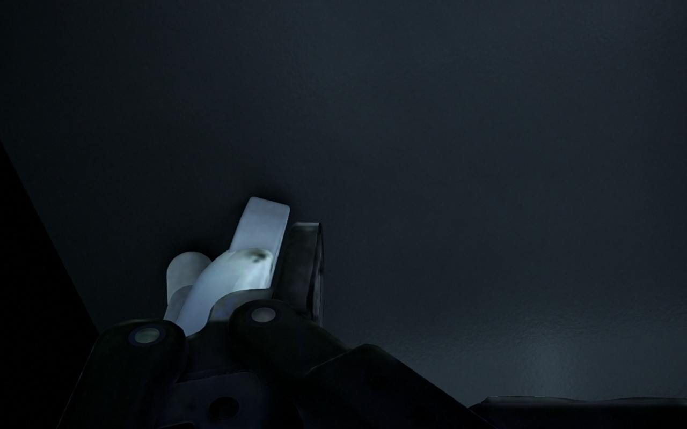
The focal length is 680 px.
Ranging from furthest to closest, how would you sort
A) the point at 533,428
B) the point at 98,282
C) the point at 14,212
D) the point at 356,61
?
the point at 14,212 > the point at 98,282 > the point at 356,61 > the point at 533,428

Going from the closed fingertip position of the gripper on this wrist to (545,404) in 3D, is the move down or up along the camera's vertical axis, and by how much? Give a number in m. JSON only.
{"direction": "down", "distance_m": 0.022}

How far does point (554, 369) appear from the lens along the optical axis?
47.5 centimetres

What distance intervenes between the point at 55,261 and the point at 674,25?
865 mm

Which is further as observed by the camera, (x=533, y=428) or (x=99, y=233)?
(x=99, y=233)

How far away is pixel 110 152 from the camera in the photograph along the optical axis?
442 millimetres

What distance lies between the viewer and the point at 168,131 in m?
0.43

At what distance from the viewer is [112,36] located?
415 mm

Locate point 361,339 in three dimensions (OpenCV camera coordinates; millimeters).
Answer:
(13, 87, 478)

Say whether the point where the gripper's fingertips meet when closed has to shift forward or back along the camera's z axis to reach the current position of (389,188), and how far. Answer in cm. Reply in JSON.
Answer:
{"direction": "forward", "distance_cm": 26.6}

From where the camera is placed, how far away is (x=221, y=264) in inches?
14.69

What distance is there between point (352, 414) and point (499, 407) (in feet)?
0.07

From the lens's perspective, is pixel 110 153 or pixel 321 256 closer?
pixel 321 256

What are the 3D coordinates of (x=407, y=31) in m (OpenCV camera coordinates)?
(0.037, -0.107, 0.400)

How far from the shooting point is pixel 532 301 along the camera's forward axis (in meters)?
0.46

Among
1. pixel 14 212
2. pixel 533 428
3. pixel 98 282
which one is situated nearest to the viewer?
pixel 533 428

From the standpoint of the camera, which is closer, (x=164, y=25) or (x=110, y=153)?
(x=164, y=25)

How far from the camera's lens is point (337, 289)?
1.526 feet

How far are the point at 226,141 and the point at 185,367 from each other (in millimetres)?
335

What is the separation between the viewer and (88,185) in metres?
0.45

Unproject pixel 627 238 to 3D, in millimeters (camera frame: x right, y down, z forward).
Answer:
(181, 15, 436)

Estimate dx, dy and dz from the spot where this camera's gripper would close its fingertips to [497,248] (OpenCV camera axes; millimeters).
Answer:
(63, 17, 275)

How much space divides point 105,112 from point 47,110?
38 mm

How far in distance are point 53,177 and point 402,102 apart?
9.21 inches

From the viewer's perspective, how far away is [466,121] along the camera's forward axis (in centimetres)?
41.7

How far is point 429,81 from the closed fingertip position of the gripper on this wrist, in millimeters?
254

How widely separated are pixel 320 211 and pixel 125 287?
151 mm
